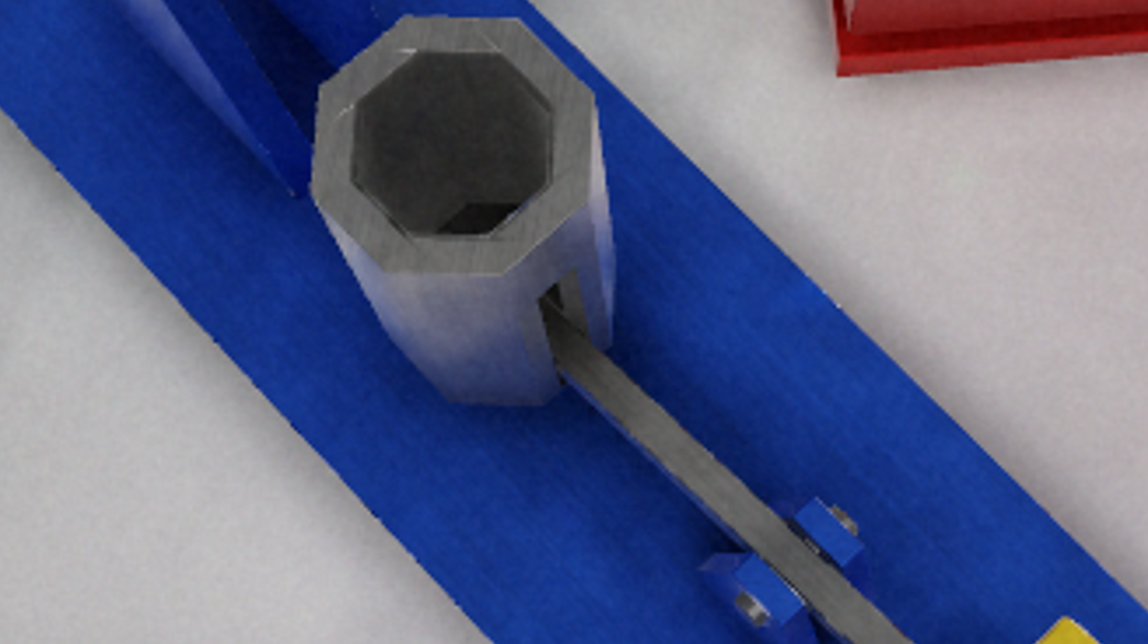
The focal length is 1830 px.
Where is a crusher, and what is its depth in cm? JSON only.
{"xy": [327, 173], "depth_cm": 23.0}
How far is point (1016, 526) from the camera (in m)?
0.28
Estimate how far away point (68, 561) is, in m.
0.29
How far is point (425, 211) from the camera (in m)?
0.27
